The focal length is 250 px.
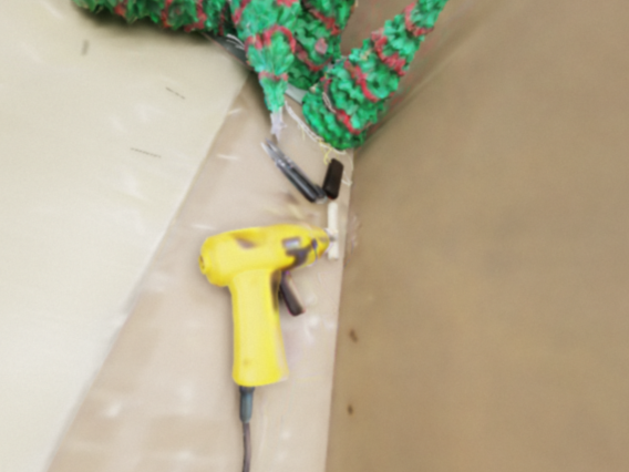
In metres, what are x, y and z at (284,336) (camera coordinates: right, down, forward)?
(-0.032, 0.087, 0.205)

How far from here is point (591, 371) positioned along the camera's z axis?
4.84 inches

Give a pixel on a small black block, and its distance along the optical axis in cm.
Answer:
(334, 167), 32.8 cm

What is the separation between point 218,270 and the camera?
164 millimetres

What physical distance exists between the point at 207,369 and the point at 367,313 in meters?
0.138

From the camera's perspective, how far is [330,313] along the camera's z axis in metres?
0.246

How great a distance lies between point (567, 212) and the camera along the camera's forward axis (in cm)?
15.9

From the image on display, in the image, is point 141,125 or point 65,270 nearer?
point 65,270

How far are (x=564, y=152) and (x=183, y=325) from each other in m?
0.258

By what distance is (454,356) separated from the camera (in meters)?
0.161

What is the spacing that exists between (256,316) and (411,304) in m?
0.116

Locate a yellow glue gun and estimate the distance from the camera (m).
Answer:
[255,285], 0.176 m

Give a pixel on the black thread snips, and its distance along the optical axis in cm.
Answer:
(316, 192), 29.3 cm

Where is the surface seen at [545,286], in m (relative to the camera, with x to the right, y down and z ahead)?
(0.112, 0.028, 0.149)

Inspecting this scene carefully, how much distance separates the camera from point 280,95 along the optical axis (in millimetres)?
280

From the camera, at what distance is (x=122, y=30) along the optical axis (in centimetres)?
22.5

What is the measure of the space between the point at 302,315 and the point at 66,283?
0.176m

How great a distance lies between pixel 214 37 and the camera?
295 mm

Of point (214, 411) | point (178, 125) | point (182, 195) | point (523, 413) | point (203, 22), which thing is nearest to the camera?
point (523, 413)

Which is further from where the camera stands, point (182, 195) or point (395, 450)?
point (182, 195)
